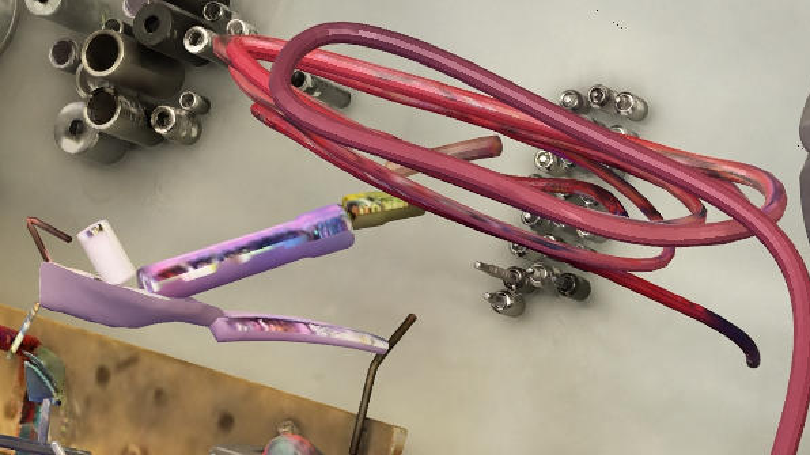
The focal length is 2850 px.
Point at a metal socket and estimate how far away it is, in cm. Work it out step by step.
Location: (118, 116)
Edges: (118, 136), (132, 95)
Span in the image = √((132 - 118)² + (136 - 95)²) = 43 px
True span ≈ 2.8 cm
Distance = focal length × true span / span in the image = 2850 × 2.8 / 43 = 185.6 cm
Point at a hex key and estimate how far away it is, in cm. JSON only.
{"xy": [356, 435], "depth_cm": 156.6}
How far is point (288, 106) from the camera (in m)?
1.141
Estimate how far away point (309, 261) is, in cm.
172.5
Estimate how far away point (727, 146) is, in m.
1.626
